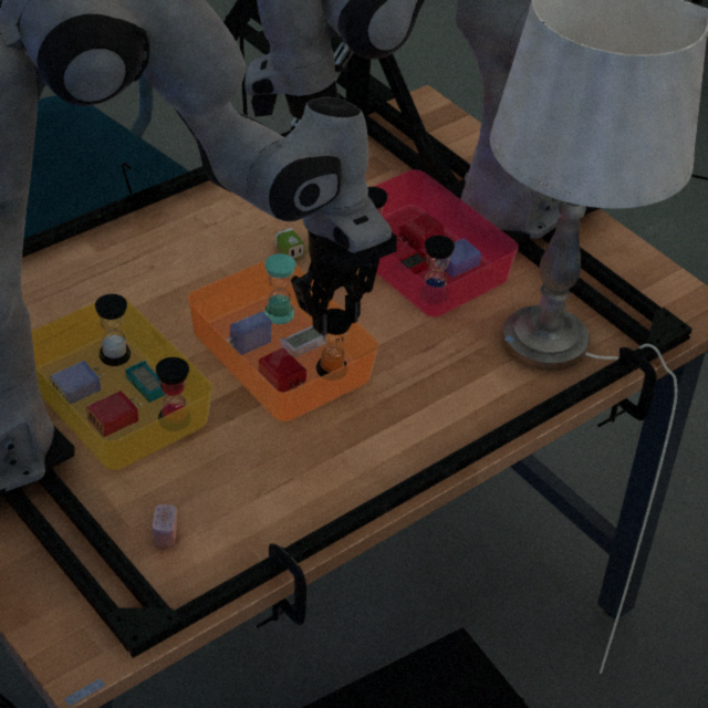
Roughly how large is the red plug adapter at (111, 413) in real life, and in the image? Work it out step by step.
Real size ≈ 6.5 cm
Edge pixels: (91, 423), (133, 403)
Size in the image = √((133 − 91)² + (423 − 403)²) = 47 px
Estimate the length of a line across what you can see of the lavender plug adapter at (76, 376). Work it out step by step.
Real size ≈ 5.1 cm
Edge pixels: (71, 365), (86, 397)
Size in the image = √((86 − 71)² + (397 − 365)²) = 35 px
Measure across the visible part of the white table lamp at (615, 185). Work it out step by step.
Real size ≈ 22.2 cm
Edge pixels: (510, 174), (678, 192)
Size in the image = √((678 − 510)² + (192 − 174)²) = 169 px
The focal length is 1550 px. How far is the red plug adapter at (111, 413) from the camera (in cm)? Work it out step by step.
Distance = focal length × real size ÷ size in the image = 1550 × 6.5 ÷ 47 = 214.4 cm
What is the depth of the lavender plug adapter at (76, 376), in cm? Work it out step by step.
Distance = focal length × real size ÷ size in the image = 1550 × 5.1 ÷ 35 = 225.9 cm
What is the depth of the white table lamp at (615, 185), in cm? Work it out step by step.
Distance = focal length × real size ÷ size in the image = 1550 × 22.2 ÷ 169 = 203.6 cm
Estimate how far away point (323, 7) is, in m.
2.151
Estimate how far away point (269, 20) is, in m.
2.127
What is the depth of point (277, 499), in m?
2.099
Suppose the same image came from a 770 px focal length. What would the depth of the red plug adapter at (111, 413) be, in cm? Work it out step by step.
Distance = focal length × real size ÷ size in the image = 770 × 6.5 ÷ 47 = 106.5 cm
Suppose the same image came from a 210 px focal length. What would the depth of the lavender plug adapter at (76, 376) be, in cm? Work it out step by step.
Distance = focal length × real size ÷ size in the image = 210 × 5.1 ÷ 35 = 30.6 cm
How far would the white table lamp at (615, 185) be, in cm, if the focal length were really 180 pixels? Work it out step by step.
Distance = focal length × real size ÷ size in the image = 180 × 22.2 ÷ 169 = 23.6 cm
